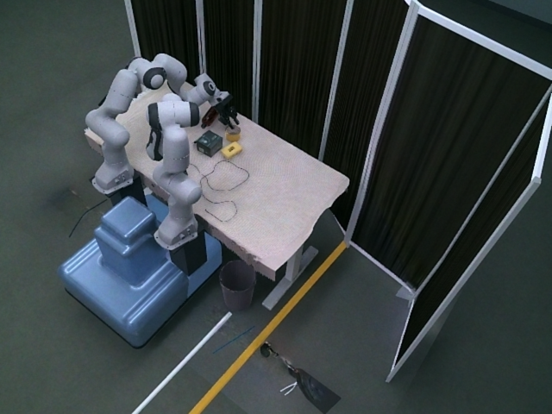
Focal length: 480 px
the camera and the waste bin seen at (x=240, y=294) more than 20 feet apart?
no

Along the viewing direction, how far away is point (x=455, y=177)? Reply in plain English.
Estimated at 7.4 feet.

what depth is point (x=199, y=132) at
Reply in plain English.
It's roughly 9.3 feet from the lens.

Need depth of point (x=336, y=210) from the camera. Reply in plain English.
Depth: 10.7 feet.

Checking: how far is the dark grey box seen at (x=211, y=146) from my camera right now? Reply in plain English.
The camera is 8.8 feet from the dark grey box seen at (x=211, y=146).

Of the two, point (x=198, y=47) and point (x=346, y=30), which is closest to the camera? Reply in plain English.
Point (x=346, y=30) is closer.

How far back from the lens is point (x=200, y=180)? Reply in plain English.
The depth is 8.6 feet.

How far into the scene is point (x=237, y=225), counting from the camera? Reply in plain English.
It's about 8.1 feet away.

